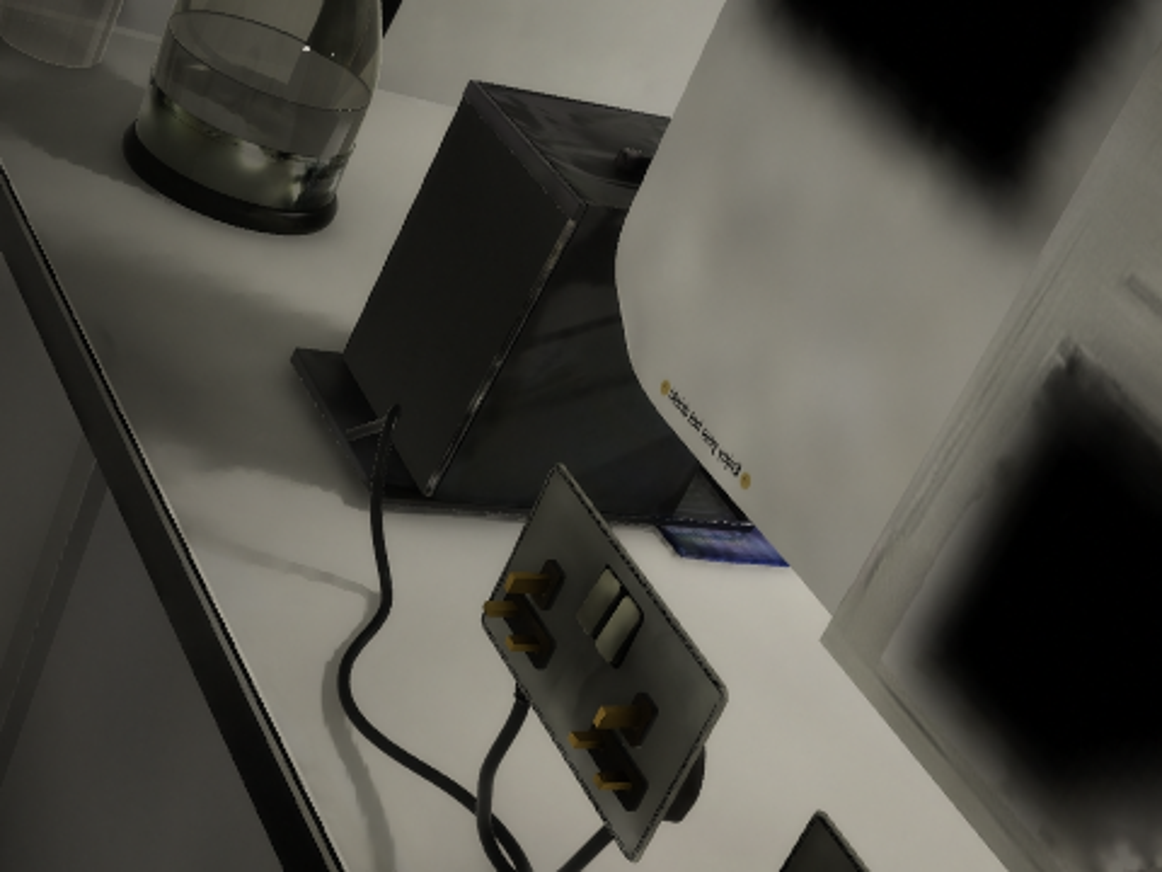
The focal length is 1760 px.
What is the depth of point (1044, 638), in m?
0.528
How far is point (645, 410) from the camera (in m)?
1.185
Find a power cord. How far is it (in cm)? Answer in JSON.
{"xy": [347, 664], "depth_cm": 95.4}
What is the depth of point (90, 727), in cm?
109.9
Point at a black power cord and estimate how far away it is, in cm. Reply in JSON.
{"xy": [487, 786], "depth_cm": 78.2}
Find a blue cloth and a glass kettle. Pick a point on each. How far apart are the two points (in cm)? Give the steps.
Blue cloth: pixel (737, 553), depth ≈ 127.8 cm
Glass kettle: pixel (248, 112), depth ≈ 133.9 cm
Difference in the image plane ≈ 49.9 cm
Depth difference = 133.9 − 127.8 = 6.1 cm
Distance = √(difference in the image plane² + depth difference²) = √(49.9² + 6.1²) = 50.3 cm
